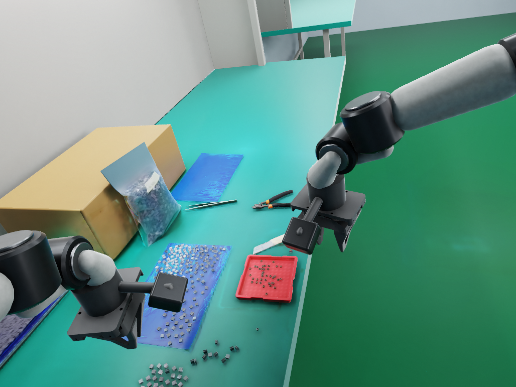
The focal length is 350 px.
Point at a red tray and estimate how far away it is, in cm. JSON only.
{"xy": [248, 291], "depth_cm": 63.0}
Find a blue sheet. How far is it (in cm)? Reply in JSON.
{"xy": [155, 318], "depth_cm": 61.9}
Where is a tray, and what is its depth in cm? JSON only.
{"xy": [28, 334], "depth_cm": 63.3}
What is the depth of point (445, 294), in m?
1.389
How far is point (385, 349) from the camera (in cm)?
125.2
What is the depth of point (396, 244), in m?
1.649
